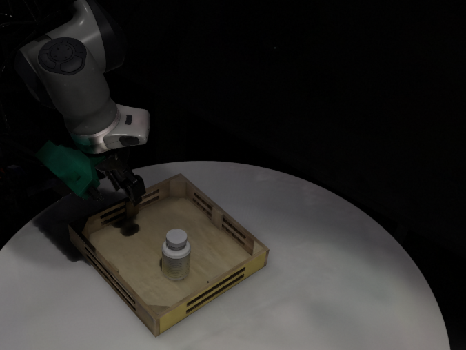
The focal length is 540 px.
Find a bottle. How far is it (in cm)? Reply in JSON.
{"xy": [177, 261], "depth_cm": 102.3}
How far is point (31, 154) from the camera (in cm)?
93.4
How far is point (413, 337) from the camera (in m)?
1.04
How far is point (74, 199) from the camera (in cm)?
119.8
